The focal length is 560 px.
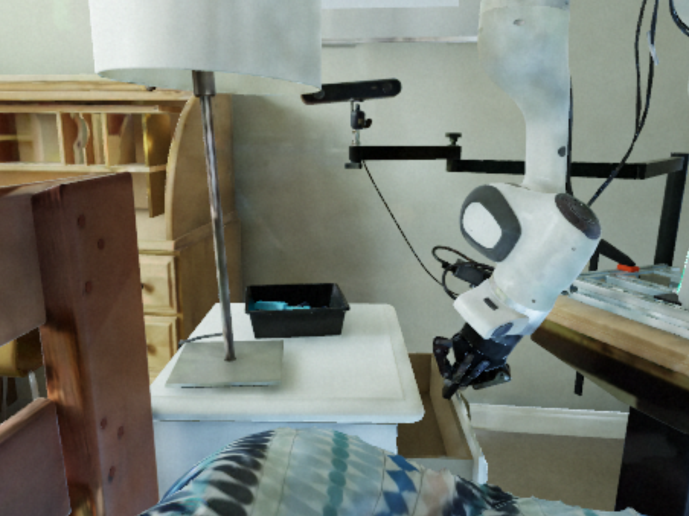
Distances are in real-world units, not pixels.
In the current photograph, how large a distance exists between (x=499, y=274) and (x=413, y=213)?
1.140 meters

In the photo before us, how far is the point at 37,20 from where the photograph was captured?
184.3 centimetres

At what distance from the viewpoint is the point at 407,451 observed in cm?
90.6

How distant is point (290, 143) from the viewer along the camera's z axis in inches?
73.05

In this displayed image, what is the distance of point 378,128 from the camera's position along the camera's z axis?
5.969ft

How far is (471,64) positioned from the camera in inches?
68.99

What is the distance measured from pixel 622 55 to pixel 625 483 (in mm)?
1304

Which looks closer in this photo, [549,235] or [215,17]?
[215,17]

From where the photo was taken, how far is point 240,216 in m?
1.926

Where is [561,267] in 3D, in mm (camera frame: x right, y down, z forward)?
(260, 11, 682)

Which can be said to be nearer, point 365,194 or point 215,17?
point 215,17

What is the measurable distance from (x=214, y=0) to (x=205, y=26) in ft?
0.087

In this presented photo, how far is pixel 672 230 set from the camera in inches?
45.53

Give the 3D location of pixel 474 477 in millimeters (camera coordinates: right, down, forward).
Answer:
(171, 289, 737)

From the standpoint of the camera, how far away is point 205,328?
95.8cm

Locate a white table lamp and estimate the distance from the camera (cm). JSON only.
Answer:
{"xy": [153, 17], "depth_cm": 54.9}

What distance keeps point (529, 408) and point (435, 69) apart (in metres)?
1.193

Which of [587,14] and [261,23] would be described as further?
[587,14]

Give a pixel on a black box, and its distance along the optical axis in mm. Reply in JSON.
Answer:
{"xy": [313, 320], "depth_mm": 905}
